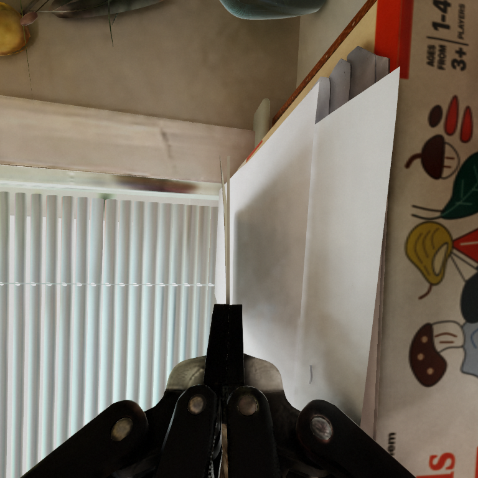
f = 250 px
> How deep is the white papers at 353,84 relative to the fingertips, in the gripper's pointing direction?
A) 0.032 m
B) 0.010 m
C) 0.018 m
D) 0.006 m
A)
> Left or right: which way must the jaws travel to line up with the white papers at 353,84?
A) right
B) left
A)
